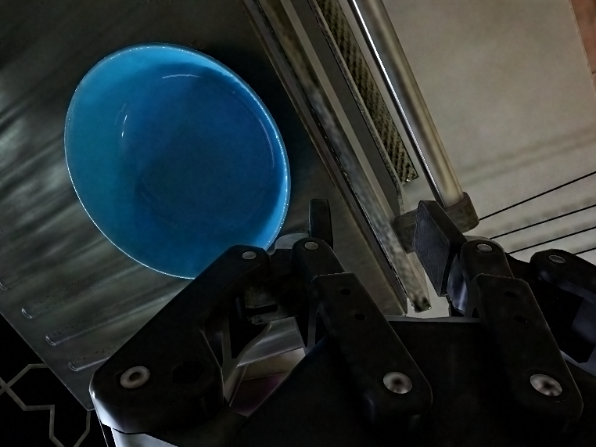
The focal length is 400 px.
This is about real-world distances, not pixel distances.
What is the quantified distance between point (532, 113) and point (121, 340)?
0.44 meters

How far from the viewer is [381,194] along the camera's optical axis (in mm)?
240

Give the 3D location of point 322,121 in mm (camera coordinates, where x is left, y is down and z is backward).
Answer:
(-13, -53, -210)

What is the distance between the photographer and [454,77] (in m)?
0.42

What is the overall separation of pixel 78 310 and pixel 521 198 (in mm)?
455

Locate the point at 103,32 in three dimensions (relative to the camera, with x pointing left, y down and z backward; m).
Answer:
(0.103, -0.101, -0.212)

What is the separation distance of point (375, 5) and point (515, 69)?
0.28 m

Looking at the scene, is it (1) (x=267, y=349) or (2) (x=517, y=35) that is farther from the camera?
(2) (x=517, y=35)

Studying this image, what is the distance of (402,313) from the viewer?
0.812ft

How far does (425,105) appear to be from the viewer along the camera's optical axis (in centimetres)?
21.1

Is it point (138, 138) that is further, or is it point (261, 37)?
point (138, 138)

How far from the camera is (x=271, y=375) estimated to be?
0.64 m

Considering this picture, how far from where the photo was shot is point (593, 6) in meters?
1.11

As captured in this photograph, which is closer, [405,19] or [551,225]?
[405,19]

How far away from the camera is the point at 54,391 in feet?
1.54

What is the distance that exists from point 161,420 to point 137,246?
0.544ft

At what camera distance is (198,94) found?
21.3cm
